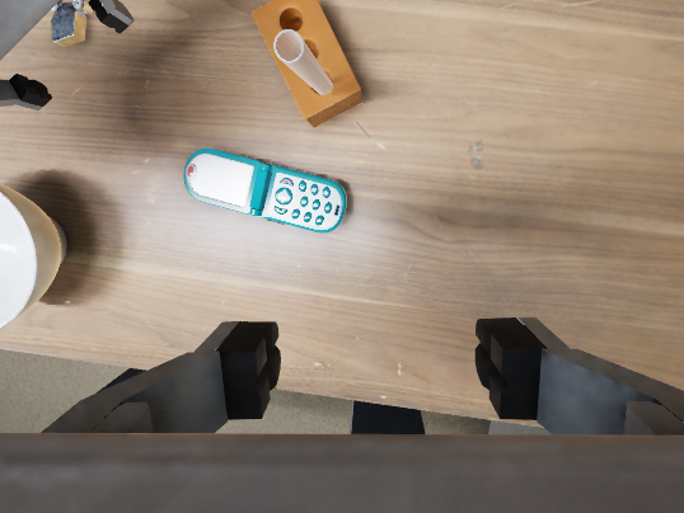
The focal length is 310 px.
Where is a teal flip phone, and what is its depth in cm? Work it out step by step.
Position in the image: (294, 189)
Edges: (184, 169), (345, 212)
Span in pixels = √((345 - 184)² + (212 - 169)²) = 167 px
Physical span ≈ 15.9 cm
Depth = focal length · physical span / span in pixels = 310 · 15.9 / 167 = 29.5 cm
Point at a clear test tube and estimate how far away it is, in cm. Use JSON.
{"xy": [294, 46], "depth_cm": 17.5}
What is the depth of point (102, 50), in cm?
30.9
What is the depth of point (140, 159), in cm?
31.8
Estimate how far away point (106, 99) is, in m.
0.314
